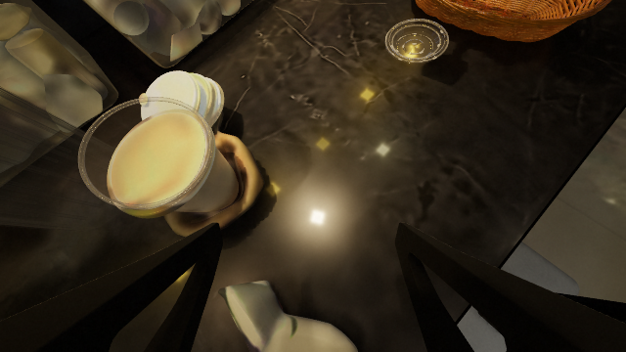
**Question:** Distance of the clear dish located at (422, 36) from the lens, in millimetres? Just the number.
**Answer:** 331

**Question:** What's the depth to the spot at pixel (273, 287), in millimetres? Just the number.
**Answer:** 238

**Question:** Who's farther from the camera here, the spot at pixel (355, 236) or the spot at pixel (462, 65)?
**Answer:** spot at pixel (462, 65)

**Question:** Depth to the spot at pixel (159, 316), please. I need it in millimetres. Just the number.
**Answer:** 244

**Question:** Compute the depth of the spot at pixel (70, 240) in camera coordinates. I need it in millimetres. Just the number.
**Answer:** 295

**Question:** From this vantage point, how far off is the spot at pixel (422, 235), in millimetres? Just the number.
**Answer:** 92

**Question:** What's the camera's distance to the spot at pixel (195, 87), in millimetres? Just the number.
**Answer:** 239

